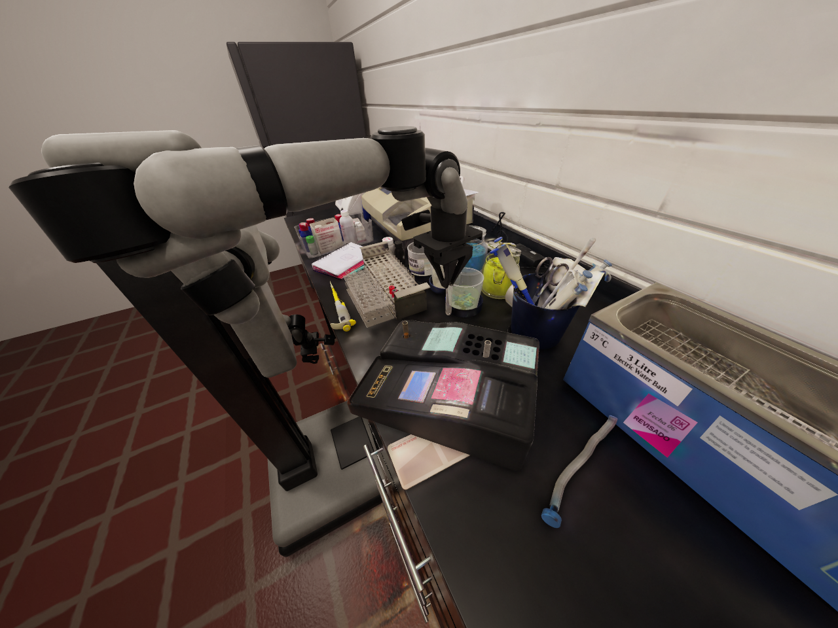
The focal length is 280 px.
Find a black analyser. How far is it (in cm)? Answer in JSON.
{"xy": [473, 405], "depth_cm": 44.5}
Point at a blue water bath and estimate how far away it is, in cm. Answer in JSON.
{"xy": [763, 443], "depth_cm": 32.9}
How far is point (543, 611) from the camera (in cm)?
33.7
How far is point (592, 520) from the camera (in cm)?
40.5
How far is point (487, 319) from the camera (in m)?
0.762
